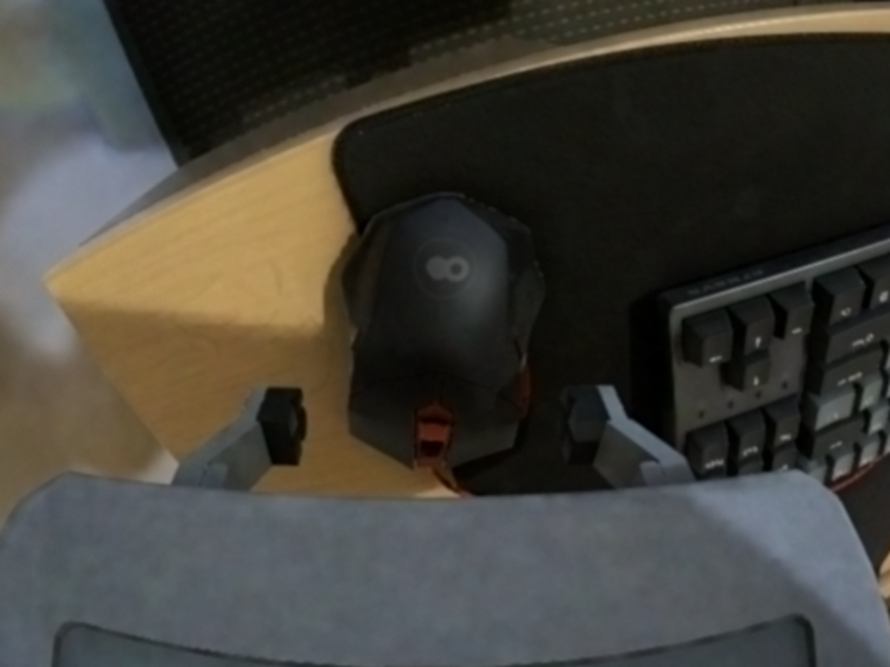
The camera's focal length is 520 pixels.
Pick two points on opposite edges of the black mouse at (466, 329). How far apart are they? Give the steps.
Actual size ≈ 5.9 cm
Opposite edges: (350, 337), (531, 326)
Size in pixels = √((531 - 350)² + (337 - 326)²) = 181 px
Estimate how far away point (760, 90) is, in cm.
14.2
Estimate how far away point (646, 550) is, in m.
0.089
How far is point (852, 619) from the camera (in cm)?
6.7
